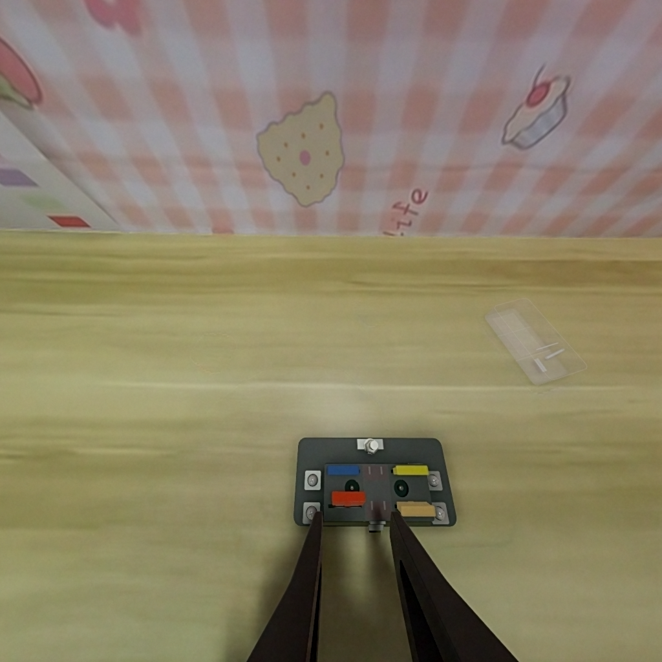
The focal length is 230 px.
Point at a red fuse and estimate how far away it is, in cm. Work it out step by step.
Pixel: (354, 498)
Endpoints: (332, 498), (365, 498)
Span in pixels = 365 - 332 = 33 px
Actual span ≈ 1.8 cm
Depth = focal length * actual span / span in pixels = 230 * 1.8 / 33 = 12.5 cm
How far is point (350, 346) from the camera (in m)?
0.198
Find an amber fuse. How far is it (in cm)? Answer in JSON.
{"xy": [408, 511], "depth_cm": 11.8}
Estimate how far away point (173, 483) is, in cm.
14.9
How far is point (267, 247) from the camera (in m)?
0.258
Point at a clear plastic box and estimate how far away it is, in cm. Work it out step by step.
Pixel: (544, 341)
Endpoints: (515, 360), (553, 326)
Span in pixels = sqrt((553 - 515)^2 + (360 - 326)^2) = 51 px
Actual span ≈ 4.3 cm
Depth = focal length * actual span / span in pixels = 230 * 4.3 / 51 = 19.4 cm
